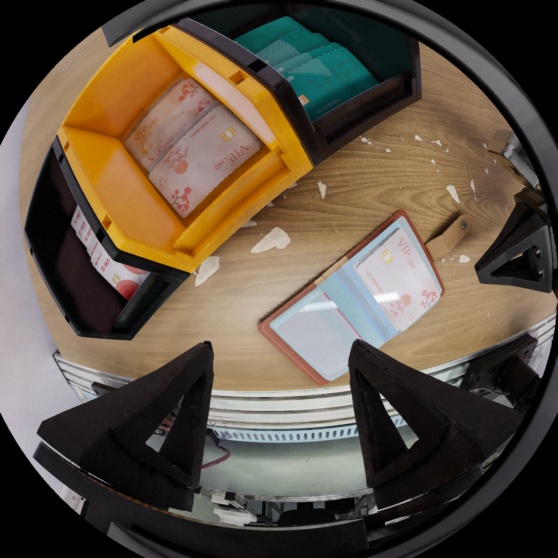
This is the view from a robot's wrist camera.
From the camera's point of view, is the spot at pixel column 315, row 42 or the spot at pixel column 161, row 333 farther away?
The spot at pixel column 161, row 333
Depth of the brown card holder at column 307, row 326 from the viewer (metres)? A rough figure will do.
Roughly 0.18 m
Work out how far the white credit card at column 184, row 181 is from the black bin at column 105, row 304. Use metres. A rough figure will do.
Roughly 0.15 m
